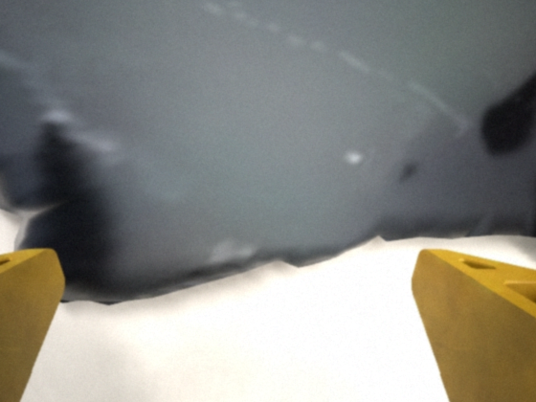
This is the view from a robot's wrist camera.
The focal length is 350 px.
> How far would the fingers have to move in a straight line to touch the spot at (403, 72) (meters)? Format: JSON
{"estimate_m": 0.141}
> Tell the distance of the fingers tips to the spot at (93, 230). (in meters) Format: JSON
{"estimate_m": 0.100}
